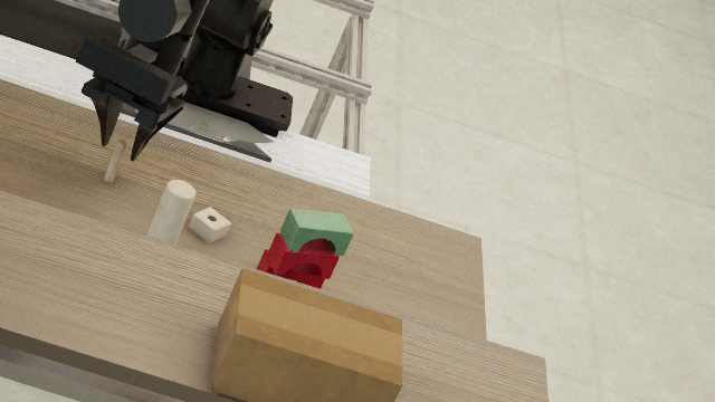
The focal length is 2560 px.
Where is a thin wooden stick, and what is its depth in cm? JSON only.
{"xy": [116, 156], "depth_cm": 256.5}
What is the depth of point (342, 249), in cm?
251.0
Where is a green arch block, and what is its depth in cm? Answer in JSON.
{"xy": [321, 222], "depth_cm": 249.5}
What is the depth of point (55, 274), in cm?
219.2
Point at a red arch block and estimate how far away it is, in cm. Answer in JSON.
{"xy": [324, 251], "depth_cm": 251.0}
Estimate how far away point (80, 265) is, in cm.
221.7
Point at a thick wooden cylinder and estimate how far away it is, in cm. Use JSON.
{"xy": [180, 206], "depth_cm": 244.0}
